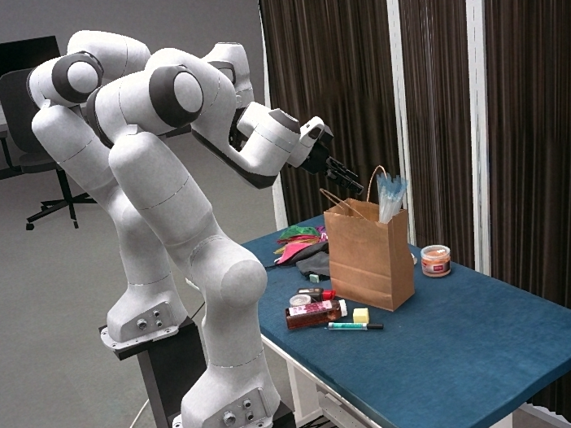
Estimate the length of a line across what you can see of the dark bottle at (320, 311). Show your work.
Actual size ≈ 14.4 cm
Edges: (285, 319), (340, 308)
Apparent size = √((340 - 285)² + (319 - 308)²) = 56 px
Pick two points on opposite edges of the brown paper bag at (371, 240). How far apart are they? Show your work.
Actual size ≈ 21.7 cm
Edges: (328, 245), (407, 236)
Apparent size = √((407 - 328)² + (245 - 236)²) = 80 px
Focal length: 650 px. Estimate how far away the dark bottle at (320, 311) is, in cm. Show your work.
Distance = focal length · actual size / apparent size = 650 · 14.4 / 56 = 167.1 cm
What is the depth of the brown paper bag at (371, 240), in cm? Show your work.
Distance = focal length · actual size / apparent size = 650 · 21.7 / 80 = 176.3 cm
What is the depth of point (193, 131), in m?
1.313
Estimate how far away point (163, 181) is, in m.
1.088
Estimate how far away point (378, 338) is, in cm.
159.9
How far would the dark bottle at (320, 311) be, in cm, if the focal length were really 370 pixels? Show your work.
Distance = focal length · actual size / apparent size = 370 · 14.4 / 56 = 95.1 cm
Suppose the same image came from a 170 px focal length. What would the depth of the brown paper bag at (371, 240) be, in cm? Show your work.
Distance = focal length · actual size / apparent size = 170 · 21.7 / 80 = 46.1 cm
